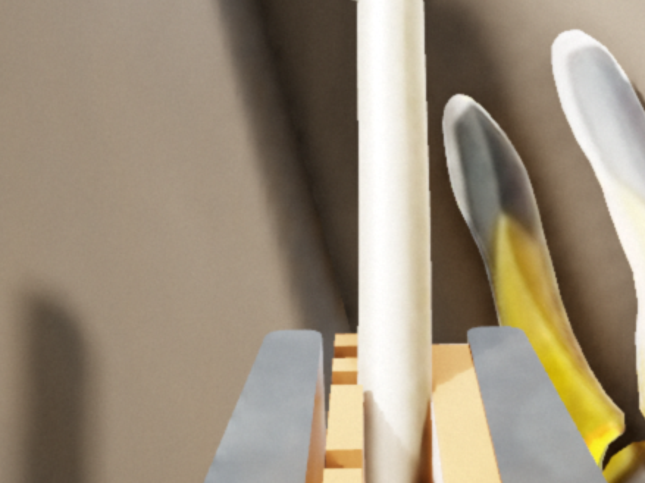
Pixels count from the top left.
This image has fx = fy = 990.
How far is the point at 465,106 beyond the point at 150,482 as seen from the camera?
~0.103 m.

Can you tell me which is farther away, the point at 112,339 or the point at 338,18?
The point at 338,18.

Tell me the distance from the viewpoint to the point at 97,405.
~0.199 m.

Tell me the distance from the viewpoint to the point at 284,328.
~0.285 m.

